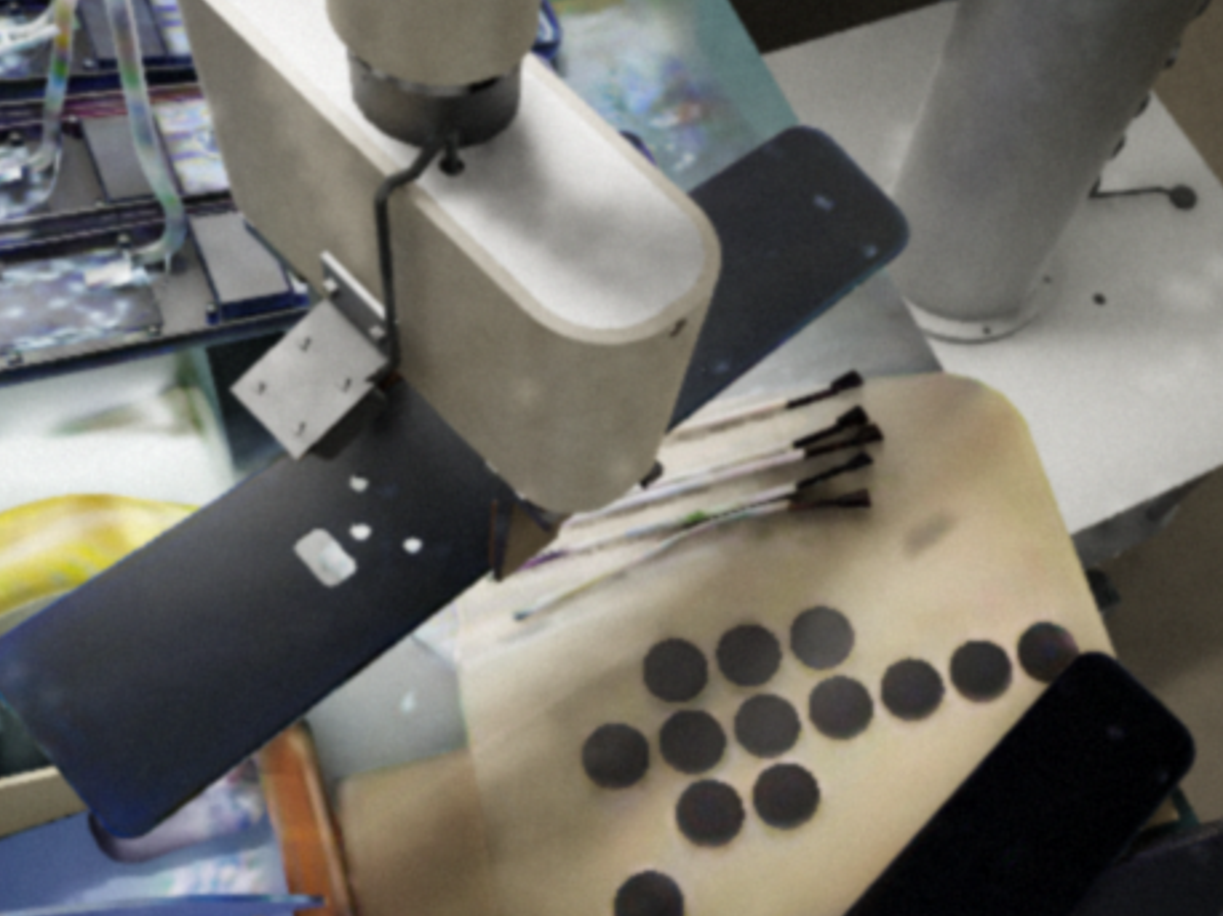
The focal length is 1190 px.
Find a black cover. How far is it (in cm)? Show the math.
Location: (89, 695)
Opposite edges: (192, 515), (330, 696)
Span in the image = sqrt((330 - 192)^2 + (696 - 515)^2) = 228 px
Real span ≈ 7.3 cm
Distance from the camera = focal length * real span / span in the image = 1190 * 7.3 / 228 = 38.1 cm
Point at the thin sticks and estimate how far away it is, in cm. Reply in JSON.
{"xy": [858, 439], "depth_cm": 61.5}
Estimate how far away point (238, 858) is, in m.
0.508
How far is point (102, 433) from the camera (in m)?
0.508
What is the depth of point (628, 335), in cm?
24.2
